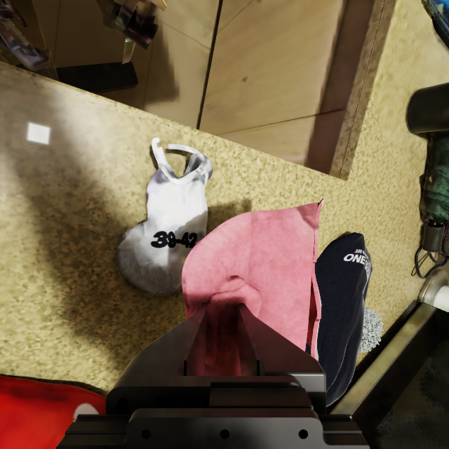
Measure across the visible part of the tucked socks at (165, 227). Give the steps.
Actual size ≈ 14.9 cm
Edges: (145, 292), (191, 147)
Apparent size = sqrt((191 - 145)^2 + (292 - 147)^2) = 152 px
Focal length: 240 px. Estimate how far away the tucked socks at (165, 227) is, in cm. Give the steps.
Distance = focal length * actual size / apparent size = 240 * 14.9 / 152 = 23.5 cm
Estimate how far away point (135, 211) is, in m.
0.237
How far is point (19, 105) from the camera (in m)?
0.180
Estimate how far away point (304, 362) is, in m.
0.086
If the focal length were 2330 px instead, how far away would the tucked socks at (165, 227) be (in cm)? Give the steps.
Distance = focal length * actual size / apparent size = 2330 * 14.9 / 152 = 228.4 cm
